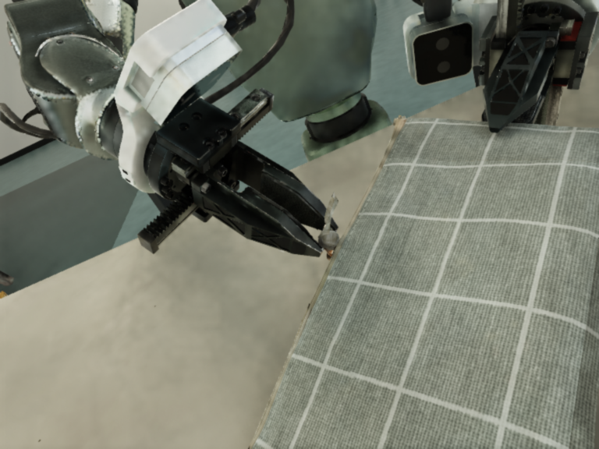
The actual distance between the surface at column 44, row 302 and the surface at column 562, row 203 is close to 0.468 meters.
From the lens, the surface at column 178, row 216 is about 0.231 meters away.
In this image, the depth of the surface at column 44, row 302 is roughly 0.435 meters.
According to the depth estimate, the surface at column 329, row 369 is 0.176 meters from the camera.
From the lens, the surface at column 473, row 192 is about 0.200 meters away.
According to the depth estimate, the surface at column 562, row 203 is 0.174 meters from the camera.
